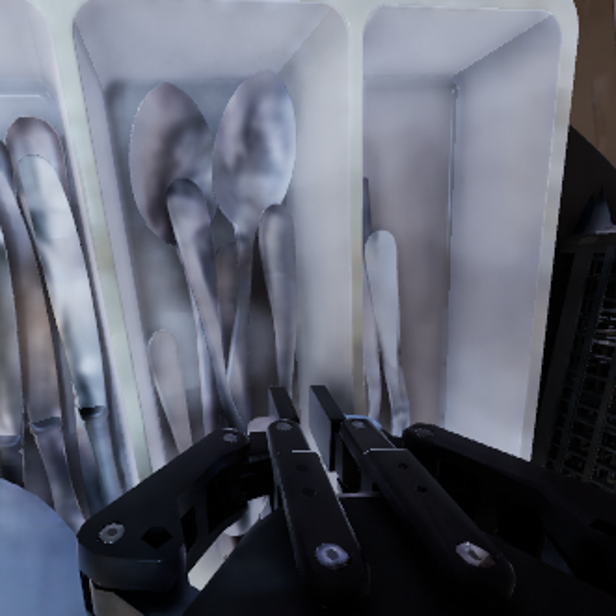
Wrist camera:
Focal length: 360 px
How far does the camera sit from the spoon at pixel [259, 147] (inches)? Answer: Approx. 6.3 inches.
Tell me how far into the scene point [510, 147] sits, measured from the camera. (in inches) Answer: Approx. 7.7 inches.
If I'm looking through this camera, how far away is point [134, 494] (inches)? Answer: Approx. 3.0 inches.
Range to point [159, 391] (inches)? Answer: Approx. 5.9 inches.
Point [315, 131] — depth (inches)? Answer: Approx. 6.0 inches.
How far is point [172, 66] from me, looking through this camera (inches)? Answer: Approx. 5.4 inches.
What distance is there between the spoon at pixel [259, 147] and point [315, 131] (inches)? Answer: Approx. 1.0 inches.
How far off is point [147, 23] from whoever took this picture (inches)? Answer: Approx. 4.4 inches.
